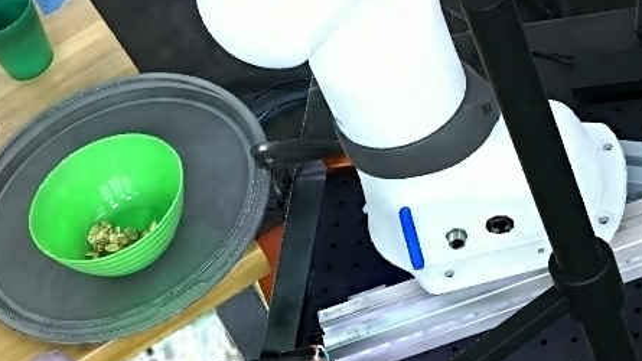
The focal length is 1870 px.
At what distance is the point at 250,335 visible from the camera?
1914mm

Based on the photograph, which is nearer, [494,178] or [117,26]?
[494,178]

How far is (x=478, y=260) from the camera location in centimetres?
154.9

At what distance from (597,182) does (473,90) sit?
0.467 feet

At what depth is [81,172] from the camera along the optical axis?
1.822 meters

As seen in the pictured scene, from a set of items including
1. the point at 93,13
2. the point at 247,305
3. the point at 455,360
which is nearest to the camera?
the point at 455,360

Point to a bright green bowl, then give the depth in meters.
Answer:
(95, 181), 1.829 meters

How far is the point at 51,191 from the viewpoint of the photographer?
1.805 meters

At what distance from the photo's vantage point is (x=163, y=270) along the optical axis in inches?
69.62

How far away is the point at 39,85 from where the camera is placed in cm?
201.9

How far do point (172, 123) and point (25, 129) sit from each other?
0.169m

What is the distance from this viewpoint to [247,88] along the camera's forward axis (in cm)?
307.2

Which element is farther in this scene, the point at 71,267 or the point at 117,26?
the point at 117,26

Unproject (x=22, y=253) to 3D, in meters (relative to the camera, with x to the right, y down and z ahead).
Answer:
(-0.297, 0.072, 1.848)

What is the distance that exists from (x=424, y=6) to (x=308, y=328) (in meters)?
0.354

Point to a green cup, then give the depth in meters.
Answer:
(19, 55), 1.997 meters

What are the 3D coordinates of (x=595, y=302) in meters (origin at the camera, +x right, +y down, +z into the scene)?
(0.173, 0.077, 1.187)

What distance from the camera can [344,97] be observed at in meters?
1.451

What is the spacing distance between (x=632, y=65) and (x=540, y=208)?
601 mm
